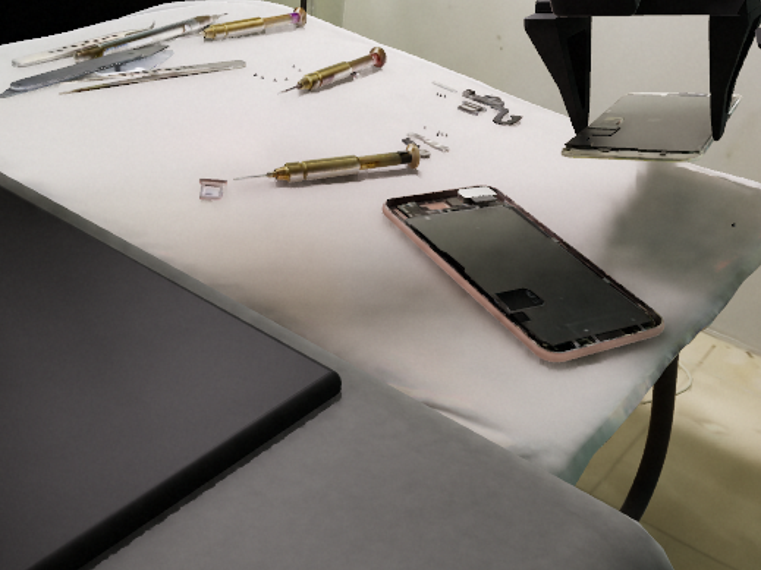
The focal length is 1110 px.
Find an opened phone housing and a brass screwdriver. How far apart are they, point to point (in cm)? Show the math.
Opened phone housing: pixel (625, 337), depth ≈ 53.3 cm
Brass screwdriver: pixel (279, 173), depth ≈ 62.8 cm
Gap across the image ≈ 20.0 cm
Depth gap = 62.8 - 53.3 = 9.5 cm
Straight-line distance = √(gap across the image² + depth gap²) = √(20.0² + 9.5²) = 22.1 cm
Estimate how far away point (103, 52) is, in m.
0.751
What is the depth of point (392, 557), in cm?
31.8
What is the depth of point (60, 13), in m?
0.907
